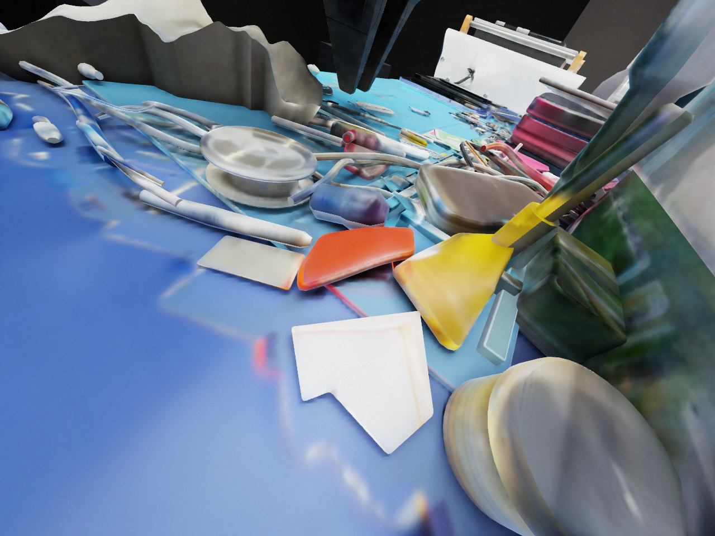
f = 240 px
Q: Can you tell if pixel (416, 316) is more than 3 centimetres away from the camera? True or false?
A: true
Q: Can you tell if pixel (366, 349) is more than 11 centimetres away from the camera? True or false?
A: false
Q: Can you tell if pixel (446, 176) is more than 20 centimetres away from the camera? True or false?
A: false
